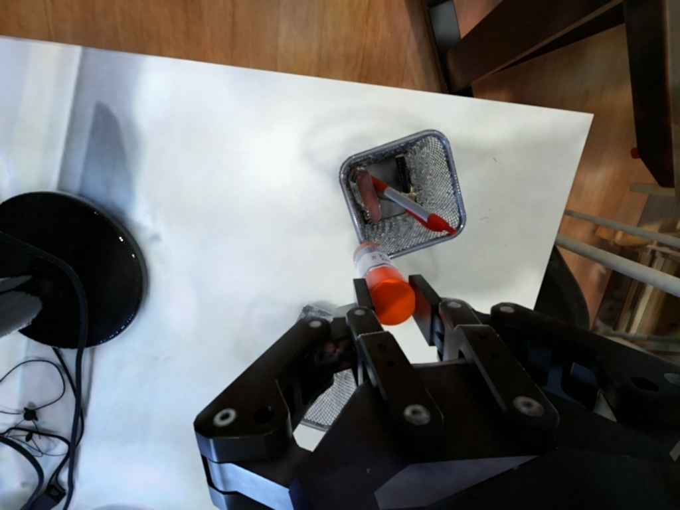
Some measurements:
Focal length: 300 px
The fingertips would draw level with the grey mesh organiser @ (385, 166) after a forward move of 219 millimeters.
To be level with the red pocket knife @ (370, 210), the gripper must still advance 183 millimeters.
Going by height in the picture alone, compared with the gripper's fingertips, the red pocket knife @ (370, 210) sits higher.
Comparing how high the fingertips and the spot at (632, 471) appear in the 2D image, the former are higher.
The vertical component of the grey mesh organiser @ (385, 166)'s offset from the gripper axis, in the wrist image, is 66 millimeters up.
